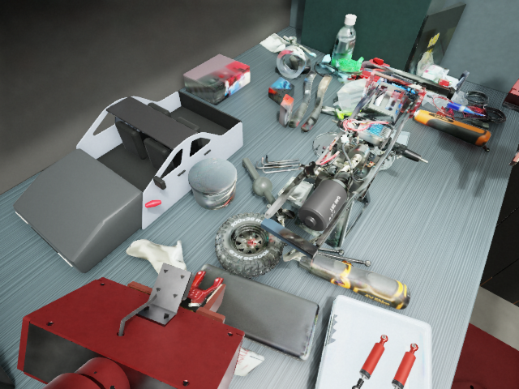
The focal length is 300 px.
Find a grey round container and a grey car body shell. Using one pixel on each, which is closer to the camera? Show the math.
Grey round container: pixel (206, 187), depth ≈ 47.3 cm
Grey car body shell: pixel (79, 219), depth ≈ 42.0 cm
Comparison: 42.0 < 47.3
Closer: grey car body shell
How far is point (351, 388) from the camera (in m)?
0.306
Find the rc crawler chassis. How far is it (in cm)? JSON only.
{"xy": [392, 86], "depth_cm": 46.0}
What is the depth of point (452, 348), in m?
0.377
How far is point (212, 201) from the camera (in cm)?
48.6
